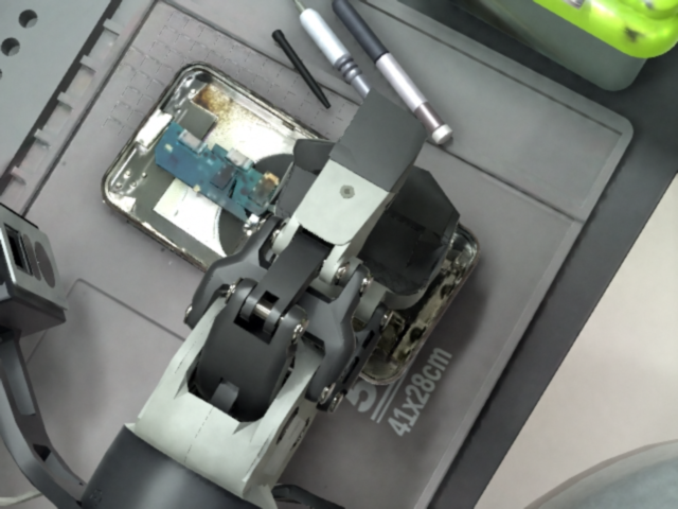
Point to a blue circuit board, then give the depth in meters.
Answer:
[206,169], 0.505 meters

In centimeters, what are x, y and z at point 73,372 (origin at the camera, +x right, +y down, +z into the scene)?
(-10.3, 4.6, 50.1)

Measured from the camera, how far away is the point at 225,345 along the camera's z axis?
36.2cm

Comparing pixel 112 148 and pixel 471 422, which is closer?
pixel 471 422

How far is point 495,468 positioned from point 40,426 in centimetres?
16.9

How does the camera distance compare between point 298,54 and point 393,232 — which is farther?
point 298,54

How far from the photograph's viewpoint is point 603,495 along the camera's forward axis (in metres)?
0.840

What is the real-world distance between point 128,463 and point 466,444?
0.508ft

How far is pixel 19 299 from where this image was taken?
405 millimetres

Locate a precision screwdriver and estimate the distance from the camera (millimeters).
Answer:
(308,21), 511 millimeters

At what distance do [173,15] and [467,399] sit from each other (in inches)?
7.71

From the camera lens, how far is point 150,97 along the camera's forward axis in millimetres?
520

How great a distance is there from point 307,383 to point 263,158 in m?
0.155

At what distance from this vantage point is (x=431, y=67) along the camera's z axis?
513 millimetres

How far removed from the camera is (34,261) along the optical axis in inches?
16.95

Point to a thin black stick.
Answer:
(293, 55)

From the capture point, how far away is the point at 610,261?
1.625 feet

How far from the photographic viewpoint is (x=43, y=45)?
0.518 m

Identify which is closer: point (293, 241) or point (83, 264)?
point (293, 241)

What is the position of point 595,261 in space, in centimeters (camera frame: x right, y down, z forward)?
(9.9, 0.3, 49.6)
